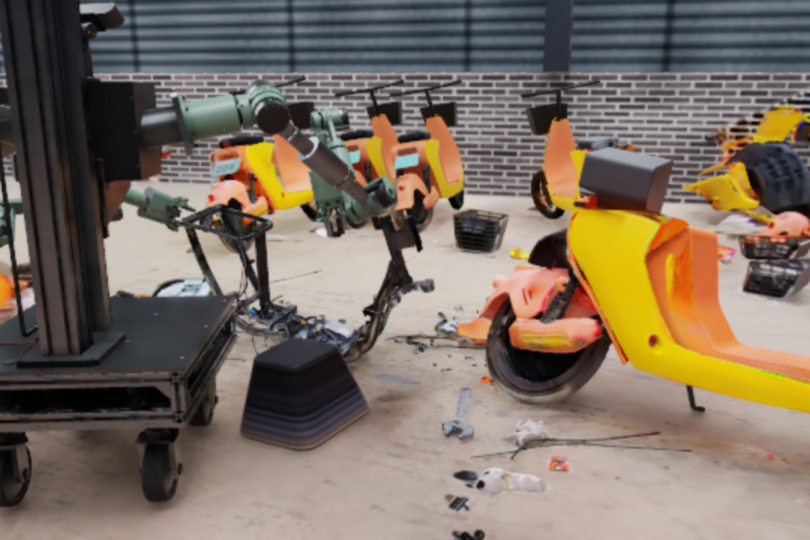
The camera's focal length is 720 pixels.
How far apart, point to point, are the black tapered block at 294,383 and the large silver adjustable wrench at 456,423? ~0.48 m
Any idea how wide the black tapered block at 294,383 is? ~0.37 m
Give me the range from the camera to the black tapered block at 294,383. ~1.94 m
